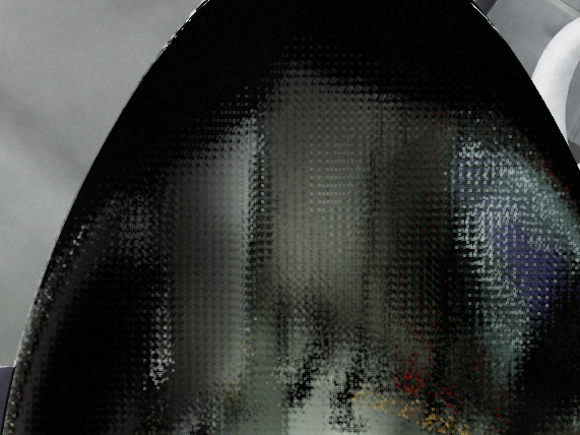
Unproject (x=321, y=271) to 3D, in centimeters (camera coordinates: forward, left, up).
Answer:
(10.6, -0.3, -0.5)

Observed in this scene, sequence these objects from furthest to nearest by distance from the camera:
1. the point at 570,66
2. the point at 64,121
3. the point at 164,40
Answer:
the point at 164,40 > the point at 64,121 > the point at 570,66

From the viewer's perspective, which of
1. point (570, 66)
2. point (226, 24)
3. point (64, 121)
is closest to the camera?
point (226, 24)

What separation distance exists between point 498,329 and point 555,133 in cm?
2.0

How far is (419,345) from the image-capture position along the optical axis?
0.360ft

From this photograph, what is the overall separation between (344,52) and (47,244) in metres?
0.274

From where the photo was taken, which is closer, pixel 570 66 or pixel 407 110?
pixel 407 110

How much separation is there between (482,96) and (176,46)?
0.025 meters

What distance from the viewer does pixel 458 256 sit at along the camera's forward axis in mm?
105

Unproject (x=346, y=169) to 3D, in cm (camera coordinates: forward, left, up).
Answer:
(10.2, -0.5, 0.4)

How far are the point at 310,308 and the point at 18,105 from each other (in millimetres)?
305

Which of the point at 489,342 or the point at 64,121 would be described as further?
the point at 64,121

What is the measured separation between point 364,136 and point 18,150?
0.973 ft

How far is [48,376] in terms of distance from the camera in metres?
0.098

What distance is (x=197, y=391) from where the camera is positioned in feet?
0.354

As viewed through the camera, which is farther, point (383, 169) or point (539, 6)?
point (539, 6)

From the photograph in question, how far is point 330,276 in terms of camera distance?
10.7cm

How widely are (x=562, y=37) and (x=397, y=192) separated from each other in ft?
0.858

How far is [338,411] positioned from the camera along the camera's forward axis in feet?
0.369

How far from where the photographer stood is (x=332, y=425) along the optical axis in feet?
0.370

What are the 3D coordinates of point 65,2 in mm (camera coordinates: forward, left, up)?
(436, 80, 76)

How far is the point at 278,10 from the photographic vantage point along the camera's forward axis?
0.093 metres

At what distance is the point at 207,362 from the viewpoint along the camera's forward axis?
0.352 ft
